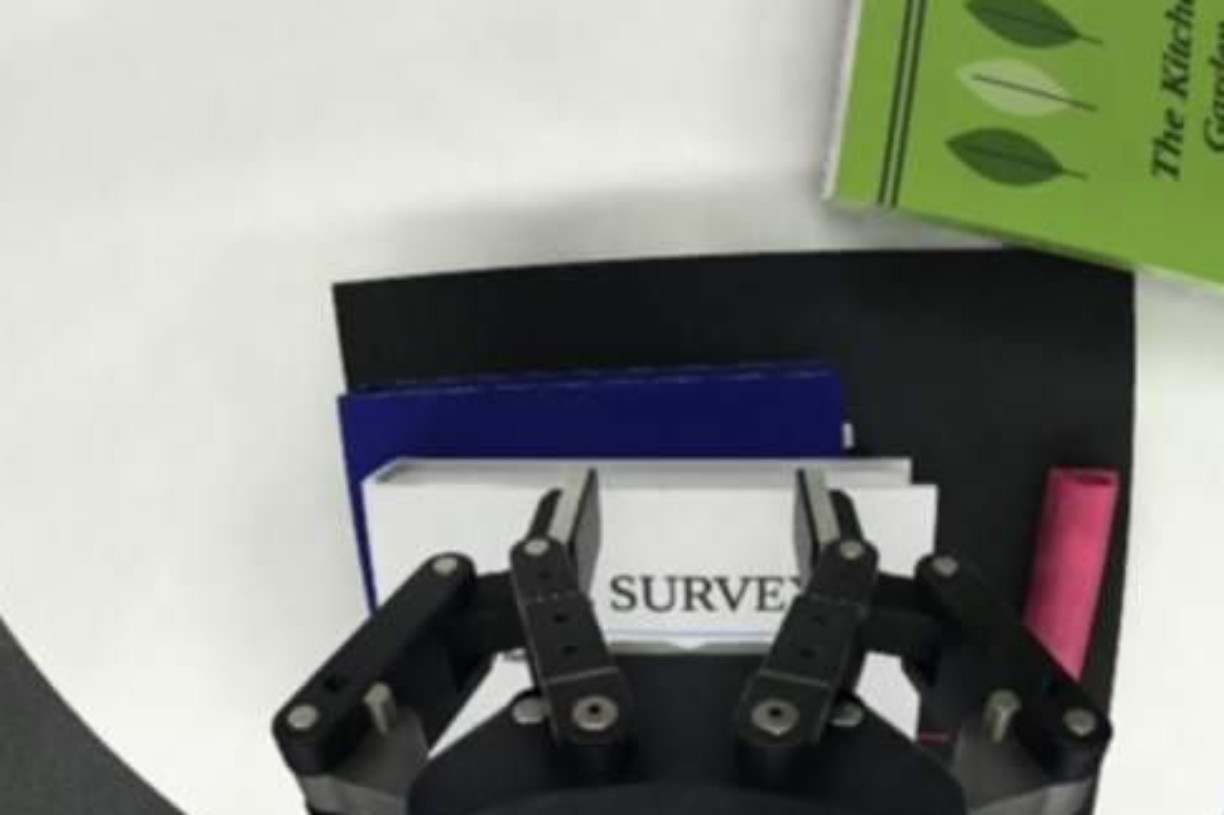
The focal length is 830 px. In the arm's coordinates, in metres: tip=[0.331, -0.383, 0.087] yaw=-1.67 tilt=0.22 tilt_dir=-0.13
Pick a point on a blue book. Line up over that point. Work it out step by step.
Blue book: pixel (463, 430)
Spot straight below the gripper: (701, 441)
Gap right in the picture ≈ -0.083 m
Gap up in the picture ≈ 0.004 m
Picture right, in the arm's axes = (cos(yaw), sin(yaw)) = (cos(-1.67), sin(-1.67)) = (-0.099, -0.995)
Picture up, in the arm's axes = (-sin(yaw), cos(yaw)) = (0.995, -0.099)
Move = gap right · picture right + gap up · picture up = -0.083 · (-0.099, -0.995) + 0.004 · (0.995, -0.099) = (0.012, 0.082) m
New position = tip + move = (0.331, -0.383) + (0.012, 0.082) = (0.343, -0.301) m
Length of the move = √(0.012² + 0.082²) = 0.083 m
Lined up before the move (within 0.02 m)? 0.083 ≥ 0.02, so no
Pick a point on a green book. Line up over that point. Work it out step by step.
Green book: pixel (1000, 29)
Spot straight below the gripper: (701, 441)
Gap right in the picture ≈ 0.118 m
Gap up in the picture ≈ 0.156 m
Picture right, in the arm's axes = (cos(yaw), sin(yaw)) = (cos(-1.67), sin(-1.67)) = (-0.099, -0.995)
Picture up, in the arm's axes = (-sin(yaw), cos(yaw)) = (0.995, -0.099)
Move = gap right · picture right + gap up · picture up = 0.118 · (-0.099, -0.995) + 0.156 · (0.995, -0.099) = (0.144, -0.133) m
New position = tip + move = (0.331, -0.383) + (0.144, -0.133) = (0.475, -0.516) m
Length of the move = √(0.144² + (-0.133)²) = 0.196 m
Lined up before the move (within 0.02 m)? 0.196 ≥ 0.02, so no
